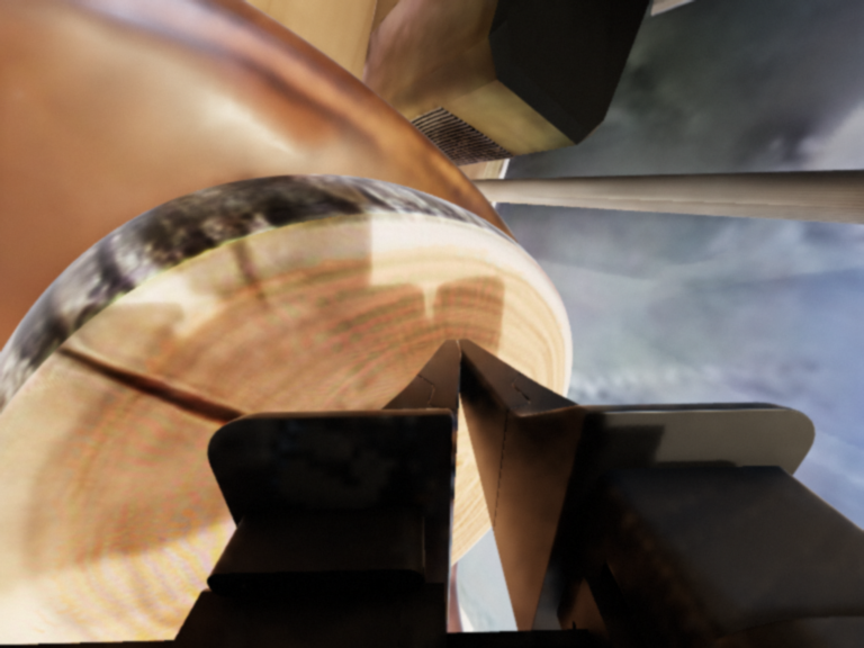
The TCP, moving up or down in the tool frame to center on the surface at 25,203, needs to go 5.0 centimetres up.
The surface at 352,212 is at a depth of 12.2 centimetres.
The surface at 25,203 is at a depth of 13.0 centimetres.
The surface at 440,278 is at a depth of 14.7 centimetres.
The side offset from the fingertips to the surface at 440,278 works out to 0.4 centimetres to the left.
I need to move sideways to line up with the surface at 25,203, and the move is 18.7 centimetres to the left.
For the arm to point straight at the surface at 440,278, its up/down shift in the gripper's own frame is 1.6 centimetres up.
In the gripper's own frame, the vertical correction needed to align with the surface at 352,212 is 4.7 centimetres up.
